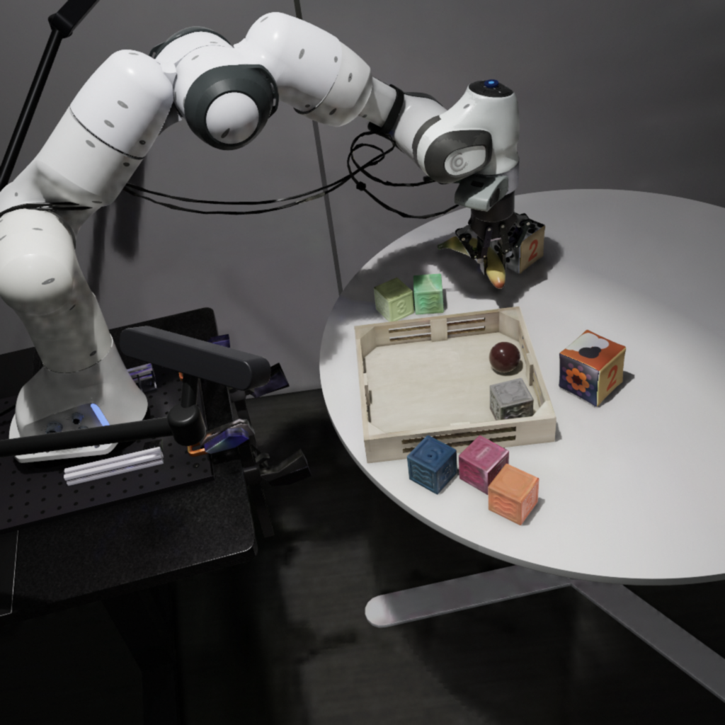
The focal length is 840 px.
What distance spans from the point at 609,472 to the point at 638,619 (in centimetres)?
74.7

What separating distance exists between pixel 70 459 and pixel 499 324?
2.498ft

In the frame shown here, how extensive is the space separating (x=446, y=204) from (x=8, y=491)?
1281mm

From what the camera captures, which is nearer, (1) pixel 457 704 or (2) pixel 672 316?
(2) pixel 672 316

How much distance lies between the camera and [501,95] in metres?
1.266

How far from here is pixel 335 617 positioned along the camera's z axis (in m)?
1.937

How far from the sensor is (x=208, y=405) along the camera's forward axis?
1423mm

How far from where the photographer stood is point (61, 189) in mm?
1081

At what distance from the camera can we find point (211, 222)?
210.9cm

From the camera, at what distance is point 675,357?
1421 millimetres

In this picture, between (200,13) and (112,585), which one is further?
(200,13)

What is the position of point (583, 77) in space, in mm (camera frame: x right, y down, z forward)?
(515, -664, 1948)

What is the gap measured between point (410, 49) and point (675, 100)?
26.07 inches

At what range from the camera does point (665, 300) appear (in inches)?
60.40

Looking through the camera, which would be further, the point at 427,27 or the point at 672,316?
the point at 427,27

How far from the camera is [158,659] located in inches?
70.10

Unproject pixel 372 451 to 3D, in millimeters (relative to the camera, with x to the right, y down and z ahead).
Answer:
(15, 138, 1299)

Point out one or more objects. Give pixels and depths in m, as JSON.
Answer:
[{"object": "brown plum toy", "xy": [507, 356], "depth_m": 1.396}, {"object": "yellow green block", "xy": [396, 302], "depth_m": 1.542}, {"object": "yellow banana toy", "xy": [498, 270], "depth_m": 1.492}, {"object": "orange block", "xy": [510, 483], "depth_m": 1.190}, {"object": "blue block", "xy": [437, 472], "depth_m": 1.225}]
